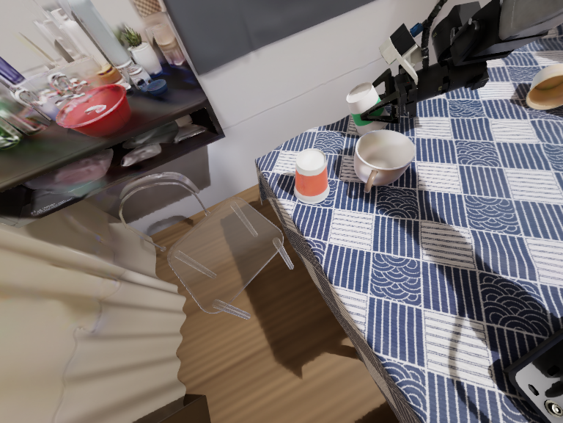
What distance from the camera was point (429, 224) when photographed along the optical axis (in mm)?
359

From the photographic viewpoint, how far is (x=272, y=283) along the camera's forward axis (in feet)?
3.54

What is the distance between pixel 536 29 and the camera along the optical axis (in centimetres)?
25.7

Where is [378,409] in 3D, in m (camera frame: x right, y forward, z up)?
(0.380, 0.784, -0.773)

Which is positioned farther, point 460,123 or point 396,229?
point 460,123

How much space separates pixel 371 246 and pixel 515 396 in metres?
0.23

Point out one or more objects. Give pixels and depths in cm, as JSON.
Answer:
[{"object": "ceramic mug", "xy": [383, 147], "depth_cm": 42.8}, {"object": "white paper cup", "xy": [365, 90], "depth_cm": 41.9}]

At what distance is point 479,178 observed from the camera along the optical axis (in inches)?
15.56

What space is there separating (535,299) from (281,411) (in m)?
0.95

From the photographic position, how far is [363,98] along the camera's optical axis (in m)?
0.41

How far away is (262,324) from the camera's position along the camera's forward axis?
0.99 meters

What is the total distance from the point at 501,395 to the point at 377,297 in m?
0.16

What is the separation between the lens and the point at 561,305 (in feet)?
0.92

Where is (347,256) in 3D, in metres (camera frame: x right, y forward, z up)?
(0.117, 0.354, -0.080)

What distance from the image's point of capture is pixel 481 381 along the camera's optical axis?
0.831 ft

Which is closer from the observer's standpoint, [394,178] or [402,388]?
[402,388]

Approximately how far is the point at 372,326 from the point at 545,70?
693 mm

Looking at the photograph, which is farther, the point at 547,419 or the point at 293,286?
the point at 293,286
